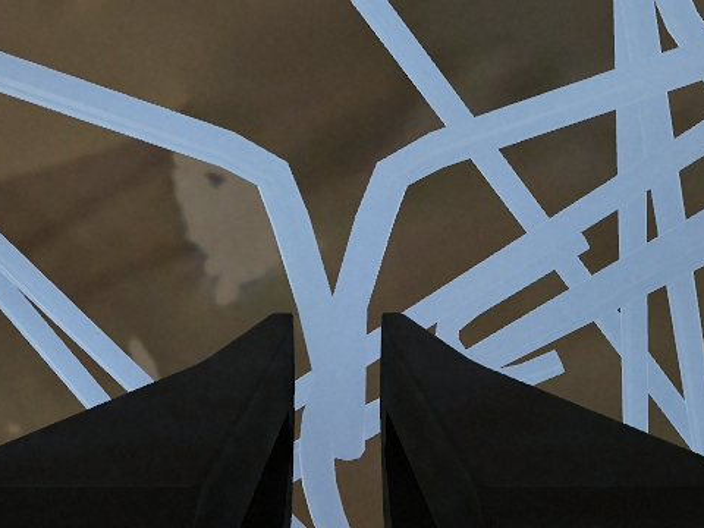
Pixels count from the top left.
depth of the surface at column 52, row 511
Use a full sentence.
Seen from the camera, the surface at column 52, row 511 lies at a depth of 6.9 cm.

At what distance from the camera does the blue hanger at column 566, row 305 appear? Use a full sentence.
The blue hanger at column 566, row 305 lies at roughly 17.3 cm from the camera.

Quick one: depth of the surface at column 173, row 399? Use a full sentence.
The image puts the surface at column 173, row 399 at a depth of 9.5 cm.

